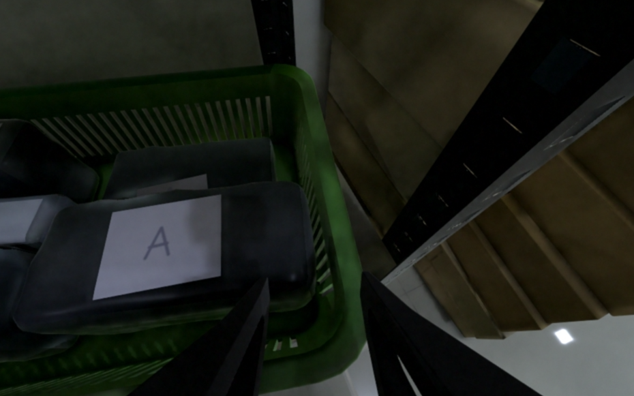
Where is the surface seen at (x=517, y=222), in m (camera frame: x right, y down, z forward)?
(0.348, 0.041, 0.448)

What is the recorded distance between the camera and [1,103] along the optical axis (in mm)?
218

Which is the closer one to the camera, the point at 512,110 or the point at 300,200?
the point at 512,110

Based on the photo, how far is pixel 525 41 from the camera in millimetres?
84

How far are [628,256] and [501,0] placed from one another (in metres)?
0.40

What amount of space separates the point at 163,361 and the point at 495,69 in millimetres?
297

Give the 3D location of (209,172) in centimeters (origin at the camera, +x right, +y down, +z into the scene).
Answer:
(-10.1, -2.5, 23.3)

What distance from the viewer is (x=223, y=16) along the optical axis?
0.27 meters

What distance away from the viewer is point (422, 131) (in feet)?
0.79

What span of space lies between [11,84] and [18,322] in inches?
9.75

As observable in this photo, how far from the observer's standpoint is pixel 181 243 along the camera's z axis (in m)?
0.16

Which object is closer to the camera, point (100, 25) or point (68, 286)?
point (68, 286)

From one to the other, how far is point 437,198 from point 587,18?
9.6 cm

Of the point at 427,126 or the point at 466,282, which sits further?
the point at 466,282

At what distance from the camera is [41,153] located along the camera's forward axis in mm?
207

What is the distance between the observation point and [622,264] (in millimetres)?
344

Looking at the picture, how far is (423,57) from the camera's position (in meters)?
0.20
